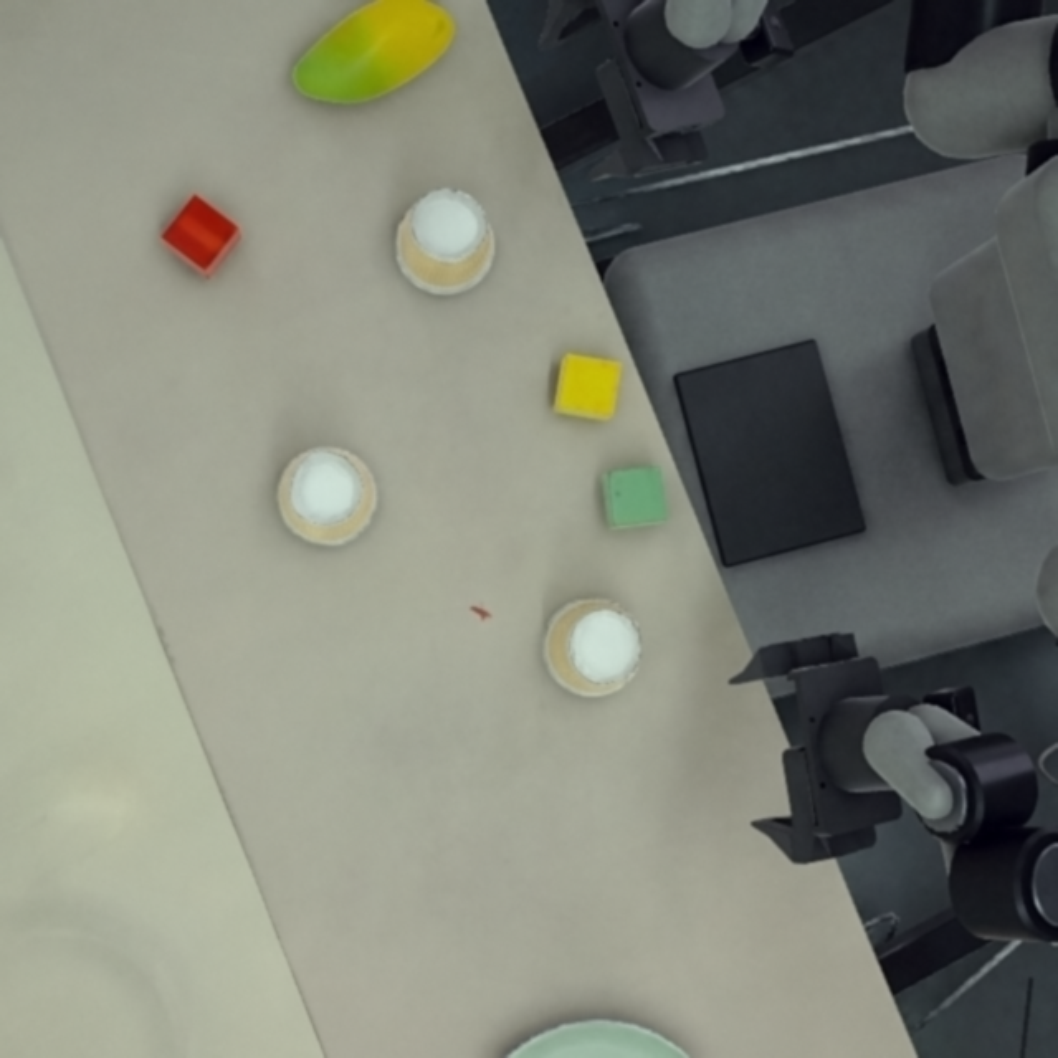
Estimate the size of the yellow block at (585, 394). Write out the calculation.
Physical span ~ 4.2 cm
Opposite edges: (582, 416), (592, 358)
Apparent span = sqrt((592 - 582)**2 + (416 - 358)**2) = 59 px
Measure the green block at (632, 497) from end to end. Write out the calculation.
Physical span ~ 4.2 cm
Opposite edges: (605, 501), (664, 493)
Apparent span = sqrt((664 - 605)**2 + (501 - 493)**2) = 60 px
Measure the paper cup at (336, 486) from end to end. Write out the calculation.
Physical span ~ 7.0 cm
Opposite edges: (292, 531), (362, 461)
Apparent span = sqrt((362 - 292)**2 + (531 - 461)**2) = 99 px
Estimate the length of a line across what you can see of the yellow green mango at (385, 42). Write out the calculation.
Physical span ~ 11.2 cm
Opposite edges: (307, 95), (439, 7)
Apparent span = sqrt((439 - 307)**2 + (95 - 7)**2) = 159 px
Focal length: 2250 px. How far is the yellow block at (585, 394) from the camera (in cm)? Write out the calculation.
Distance from the camera = focal length * physical span / apparent span = 2250 * 4.2 / 59 = 160.2 cm
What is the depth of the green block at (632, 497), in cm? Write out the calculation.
Distance from the camera = focal length * physical span / apparent span = 2250 * 4.2 / 60 = 157.5 cm
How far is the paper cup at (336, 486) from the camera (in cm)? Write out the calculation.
Distance from the camera = focal length * physical span / apparent span = 2250 * 7.0 / 99 = 159.1 cm
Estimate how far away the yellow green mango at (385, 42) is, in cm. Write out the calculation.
Distance from the camera = focal length * physical span / apparent span = 2250 * 11.2 / 159 = 158.5 cm
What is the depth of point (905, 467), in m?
2.246
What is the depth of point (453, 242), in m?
1.544
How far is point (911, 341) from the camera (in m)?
2.242
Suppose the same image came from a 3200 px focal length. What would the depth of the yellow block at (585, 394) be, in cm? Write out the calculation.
Distance from the camera = focal length * physical span / apparent span = 3200 * 4.2 / 59 = 227.8 cm
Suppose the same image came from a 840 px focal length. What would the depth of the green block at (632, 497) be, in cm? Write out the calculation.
Distance from the camera = focal length * physical span / apparent span = 840 * 4.2 / 60 = 58.8 cm
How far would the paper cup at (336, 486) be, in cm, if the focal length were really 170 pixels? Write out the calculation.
Distance from the camera = focal length * physical span / apparent span = 170 * 7.0 / 99 = 12.0 cm
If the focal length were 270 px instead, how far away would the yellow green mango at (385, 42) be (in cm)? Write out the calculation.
Distance from the camera = focal length * physical span / apparent span = 270 * 11.2 / 159 = 19.0 cm
